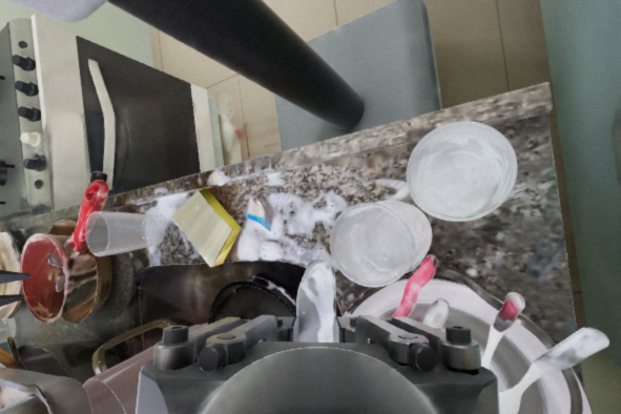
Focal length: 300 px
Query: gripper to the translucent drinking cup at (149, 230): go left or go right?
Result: left
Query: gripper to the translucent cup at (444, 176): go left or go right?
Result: right
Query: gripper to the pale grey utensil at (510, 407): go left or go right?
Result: right
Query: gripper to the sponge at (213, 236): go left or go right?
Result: left
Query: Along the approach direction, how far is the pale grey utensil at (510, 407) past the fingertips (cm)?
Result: 9cm
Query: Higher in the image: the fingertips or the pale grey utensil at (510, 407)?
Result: the fingertips
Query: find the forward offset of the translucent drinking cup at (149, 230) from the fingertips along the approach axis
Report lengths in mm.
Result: 286mm
